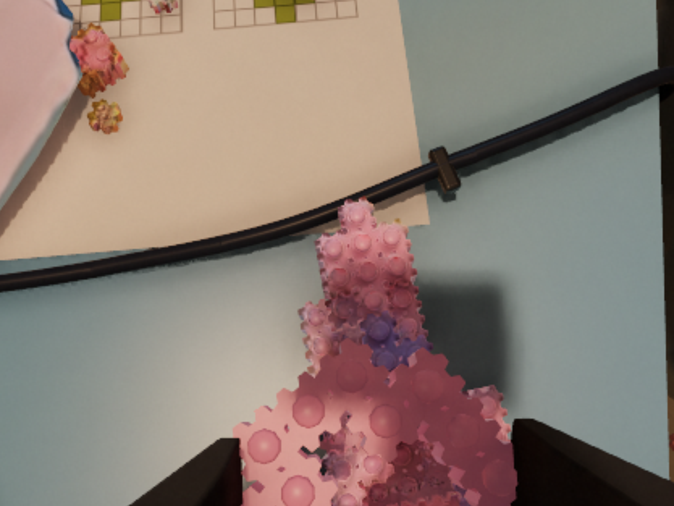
Pixel <653, 73> lies at roughly 22.8 centimetres from the camera.
Of the pink block assembly @ <422, 401> and the black cable @ <285, 228>, nearest the camera position is the pink block assembly.
Measured from the camera, pixel <353, 164> is 23.4 centimetres away.
Checking pixel <532, 464> against pixel <133, 223>, the farther from the camera turns out to be pixel <133, 223>.
Pixel <340, 311> lies at roughly 19.3 centimetres from the camera.
From the viewpoint of this photo, pixel <31, 196> is 23.1 centimetres away.
